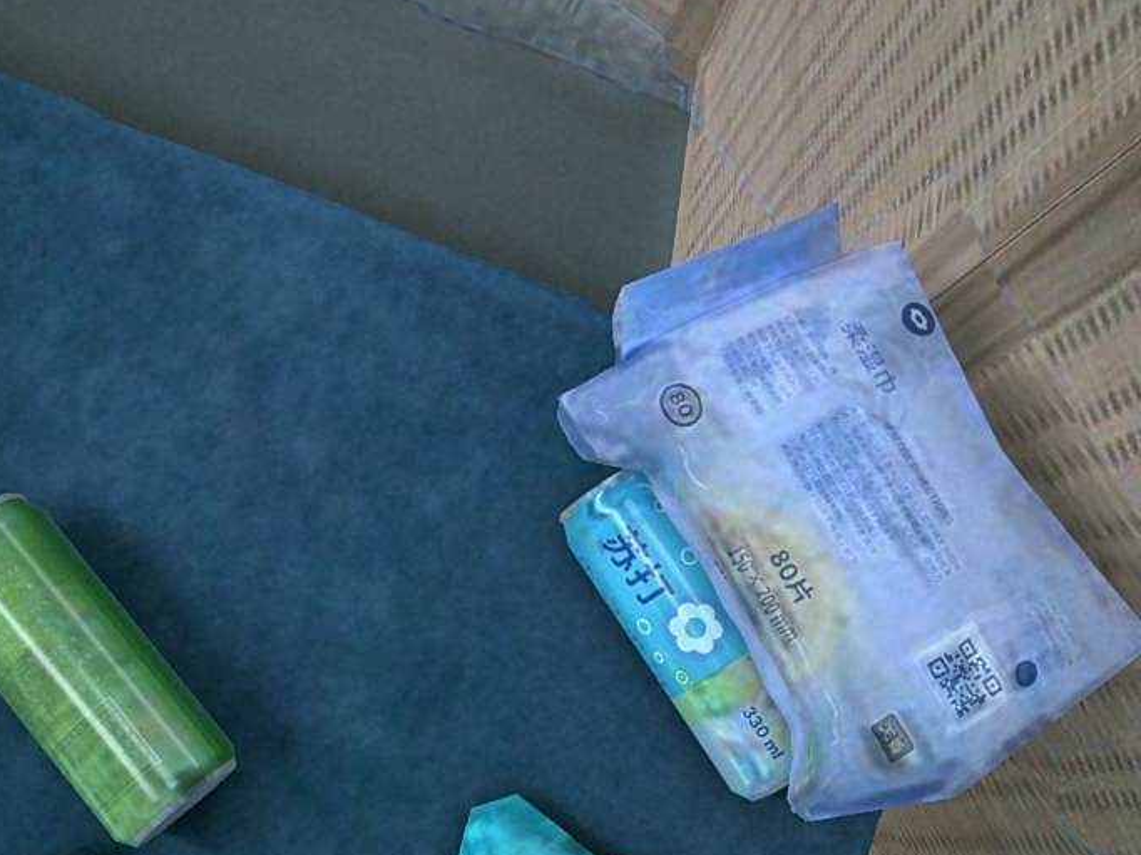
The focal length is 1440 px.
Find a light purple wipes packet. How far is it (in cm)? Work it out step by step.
Pixel: (974, 618)
Endpoints: (678, 264), (996, 764)
Span in pixels = √((996 - 678)² + (764 - 264)²) = 593 px
True span ≈ 24.0 cm
Depth = focal length · true span / span in pixels = 1440 · 24.0 / 593 = 58.3 cm
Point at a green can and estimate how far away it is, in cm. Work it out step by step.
Pixel: (5, 556)
Endpoints: (13, 711), (130, 617)
Span in pixels = √((130 - 13)² + (711 - 617)²) = 150 px
True span ≈ 5.7 cm
Depth = focal length · true span / span in pixels = 1440 · 5.7 / 150 = 54.7 cm
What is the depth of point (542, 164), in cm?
152.1
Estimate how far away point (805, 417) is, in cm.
59.3
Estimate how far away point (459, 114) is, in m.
1.52
